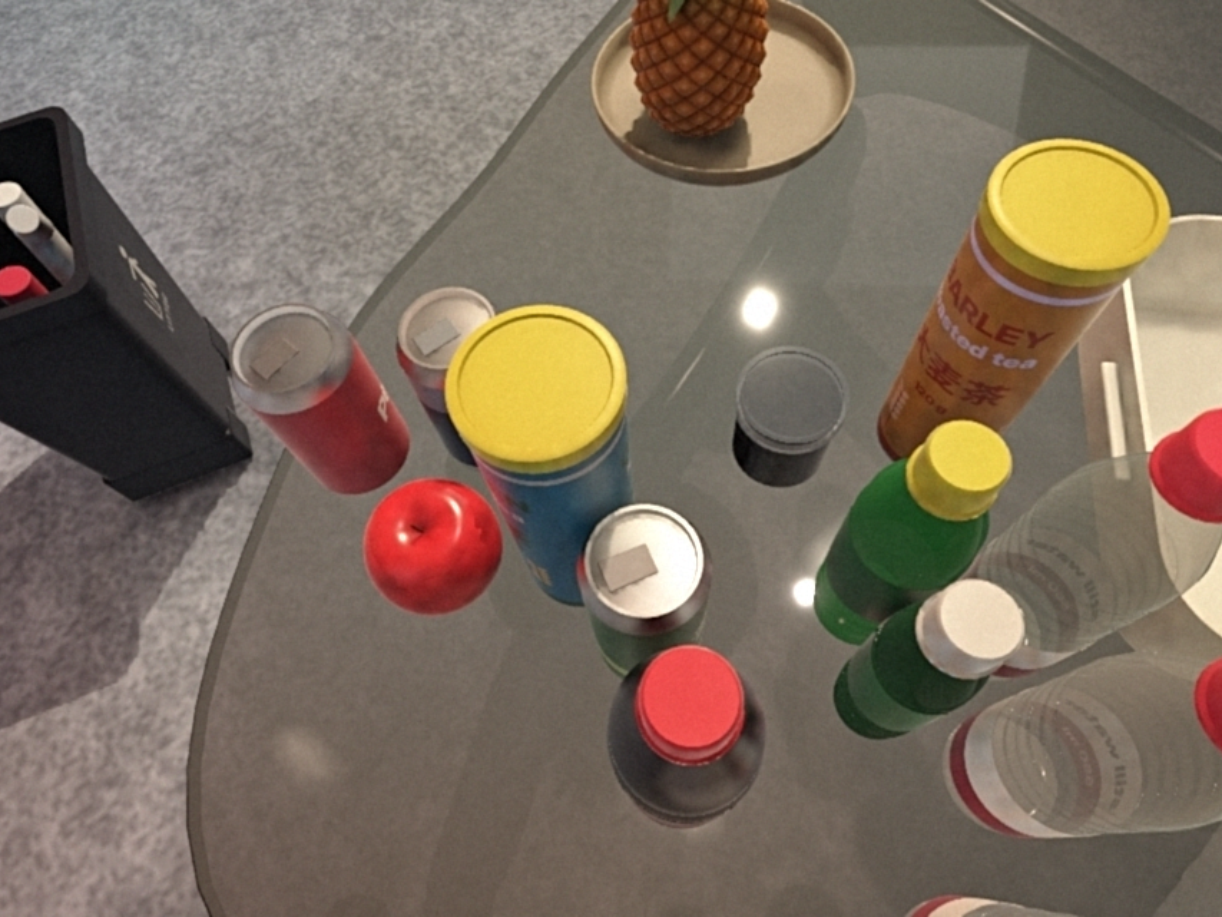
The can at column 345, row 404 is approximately seven centimetres in width.
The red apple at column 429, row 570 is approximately seven centimetres in width.
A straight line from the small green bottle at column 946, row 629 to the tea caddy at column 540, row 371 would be seventeen centimetres long.
